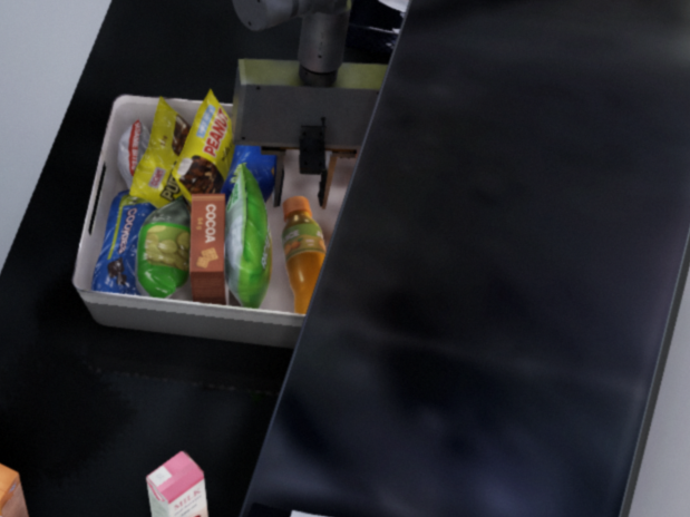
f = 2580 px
The picture puts the point at (x=172, y=191) at a depth of 2.78 metres.
Relative to the camera, the brown biscuit box located at (x=203, y=227) sits at a depth of 2.69 metres.
From the viewpoint of this photo, the green snack bag located at (x=243, y=243) is 2.65 metres away.
Measured point to point, the milk carton located at (x=174, y=480) and the green snack bag located at (x=243, y=243) are 0.27 metres apart.
The z-distance from the camera to the point at (x=20, y=398) is 2.74 metres.
The milk carton located at (x=174, y=480) appears at a camera distance of 2.55 metres.
